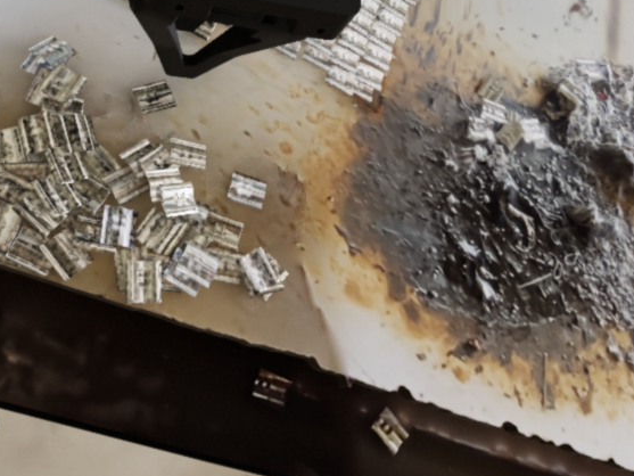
Please report the distance between the lens and the spot at column 255, row 39. (Unit: cm) Return JSON. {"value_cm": 20}
Please report the distance between the lens and the white stained board seen at column 573, row 75. (Unit: cm) Return JSON. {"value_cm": 39}
Please report the distance between the lens and the silver clip seen at column 59, row 85. (Unit: cm) Return JSON. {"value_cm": 22}
Please report the distance between the lens and the spot at column 428, row 144. (Unit: cm) Return JSON. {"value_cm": 32}
Please report the distance between the lens and the spot at column 8, row 152. (Unit: cm) Return JSON. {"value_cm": 21}
Please report the distance between the lens and the spot at column 123, row 245. (Unit: cm) Return JSON. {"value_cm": 22}
By how much does the camera's distance to the spot at column 389, row 409 exceed its distance to the spot at column 133, row 24, in cm? Return JSON. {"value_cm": 4}
